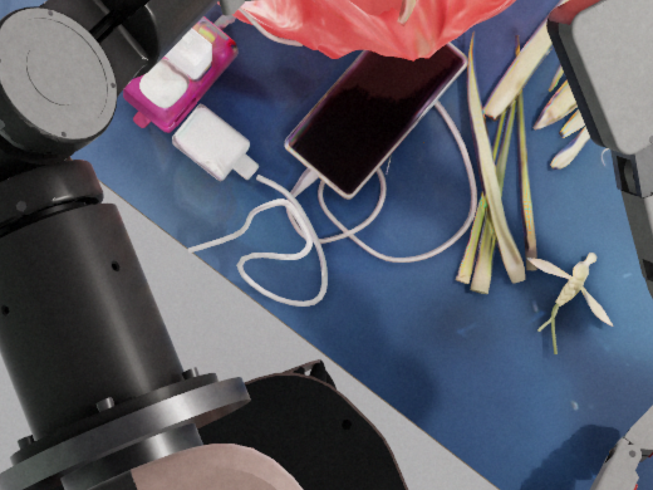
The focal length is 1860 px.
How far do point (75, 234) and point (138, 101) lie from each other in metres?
0.498

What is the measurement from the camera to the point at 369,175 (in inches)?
64.43

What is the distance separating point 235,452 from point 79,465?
10.0 centimetres

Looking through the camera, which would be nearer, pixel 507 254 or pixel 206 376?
pixel 206 376

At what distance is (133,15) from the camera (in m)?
1.182

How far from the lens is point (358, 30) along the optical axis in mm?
1560

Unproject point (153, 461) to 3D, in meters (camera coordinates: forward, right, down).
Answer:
(1.082, -0.100, 0.126)

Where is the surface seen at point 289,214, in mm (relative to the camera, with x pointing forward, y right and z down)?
(1637, -33, -27)

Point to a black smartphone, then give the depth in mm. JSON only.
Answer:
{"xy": [373, 104], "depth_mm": 1646}

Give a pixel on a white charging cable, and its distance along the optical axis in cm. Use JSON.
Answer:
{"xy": [462, 146], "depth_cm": 165.6}

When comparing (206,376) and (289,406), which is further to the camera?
(289,406)

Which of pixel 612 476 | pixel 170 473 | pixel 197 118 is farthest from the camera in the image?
pixel 197 118

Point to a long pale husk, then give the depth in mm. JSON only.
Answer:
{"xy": [509, 246], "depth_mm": 1637}

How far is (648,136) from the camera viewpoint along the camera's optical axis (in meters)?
1.332

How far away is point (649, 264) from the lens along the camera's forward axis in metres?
1.391

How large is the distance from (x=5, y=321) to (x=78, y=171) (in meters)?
0.104

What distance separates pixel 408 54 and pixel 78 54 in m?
0.477

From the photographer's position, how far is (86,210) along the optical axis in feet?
3.758

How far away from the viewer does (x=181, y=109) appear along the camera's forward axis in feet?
5.321

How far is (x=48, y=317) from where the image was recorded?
3.690ft
